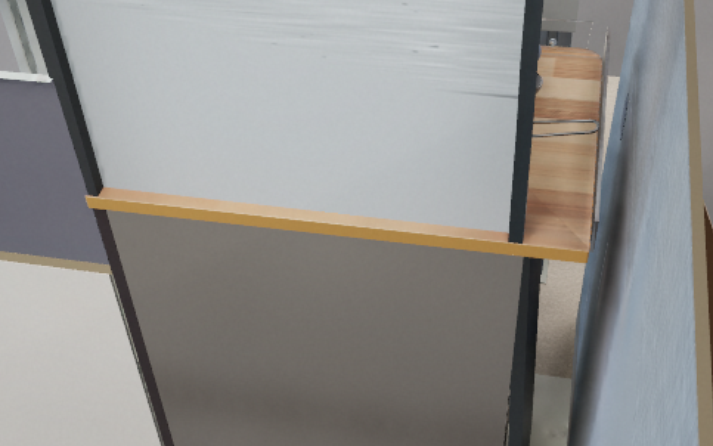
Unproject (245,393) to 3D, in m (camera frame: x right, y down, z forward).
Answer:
(-0.103, 0.159, 0.929)

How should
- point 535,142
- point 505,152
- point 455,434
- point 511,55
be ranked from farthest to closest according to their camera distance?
point 455,434
point 535,142
point 505,152
point 511,55

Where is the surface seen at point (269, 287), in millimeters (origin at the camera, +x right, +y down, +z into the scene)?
(-71, 53, 820)

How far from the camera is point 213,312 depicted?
2.812 feet

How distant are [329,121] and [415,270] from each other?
14.2cm

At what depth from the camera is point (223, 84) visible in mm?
702

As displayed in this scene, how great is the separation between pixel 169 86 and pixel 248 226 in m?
0.13

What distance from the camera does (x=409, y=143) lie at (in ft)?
2.31

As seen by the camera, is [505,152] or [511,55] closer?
[511,55]

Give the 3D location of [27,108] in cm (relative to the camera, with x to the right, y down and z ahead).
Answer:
(-24.4, -8.5, 74.0)

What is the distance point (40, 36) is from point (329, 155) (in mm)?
217

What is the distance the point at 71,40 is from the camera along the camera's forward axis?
2.309ft

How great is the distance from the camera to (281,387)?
91.1cm

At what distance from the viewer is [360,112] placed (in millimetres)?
693

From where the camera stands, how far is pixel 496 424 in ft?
2.89

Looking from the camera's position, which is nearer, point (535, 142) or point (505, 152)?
point (505, 152)

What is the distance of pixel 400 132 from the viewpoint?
2.288 feet

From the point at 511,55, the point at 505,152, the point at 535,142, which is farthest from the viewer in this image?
the point at 535,142

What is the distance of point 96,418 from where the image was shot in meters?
1.01

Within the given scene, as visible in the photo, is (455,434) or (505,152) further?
(455,434)

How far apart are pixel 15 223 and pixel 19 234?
12 millimetres

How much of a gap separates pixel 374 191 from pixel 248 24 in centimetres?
15.6

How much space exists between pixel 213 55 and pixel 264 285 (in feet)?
0.70
